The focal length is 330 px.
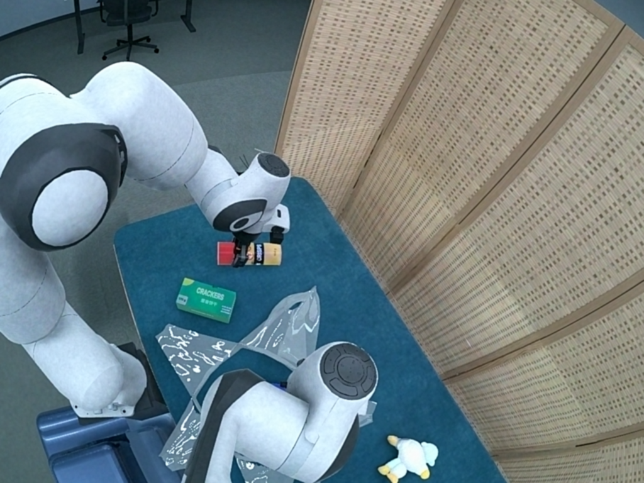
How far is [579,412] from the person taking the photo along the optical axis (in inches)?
30.25

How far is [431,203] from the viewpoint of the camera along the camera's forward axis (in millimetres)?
1147

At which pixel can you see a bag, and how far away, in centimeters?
[187, 354], 68.8 centimeters

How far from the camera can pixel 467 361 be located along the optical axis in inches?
46.93

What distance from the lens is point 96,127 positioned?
199 millimetres

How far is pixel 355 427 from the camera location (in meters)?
0.34

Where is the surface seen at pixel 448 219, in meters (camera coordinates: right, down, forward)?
(0.446, -0.076, 1.093)

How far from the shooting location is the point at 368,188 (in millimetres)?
1457

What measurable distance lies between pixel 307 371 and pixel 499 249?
0.84m

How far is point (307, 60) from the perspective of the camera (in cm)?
94.2

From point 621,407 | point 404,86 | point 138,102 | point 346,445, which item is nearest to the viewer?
point 138,102

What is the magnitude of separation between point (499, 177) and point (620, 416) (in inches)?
35.33

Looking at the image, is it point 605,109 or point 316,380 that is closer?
point 316,380

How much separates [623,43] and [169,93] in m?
0.91

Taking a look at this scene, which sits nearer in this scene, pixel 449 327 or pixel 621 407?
pixel 621 407

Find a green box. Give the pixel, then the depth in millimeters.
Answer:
[215, 296], 809 millimeters

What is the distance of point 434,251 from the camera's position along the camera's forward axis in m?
1.19

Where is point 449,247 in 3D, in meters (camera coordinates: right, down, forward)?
(0.462, 0.022, 1.121)

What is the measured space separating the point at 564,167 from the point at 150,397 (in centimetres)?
120.1
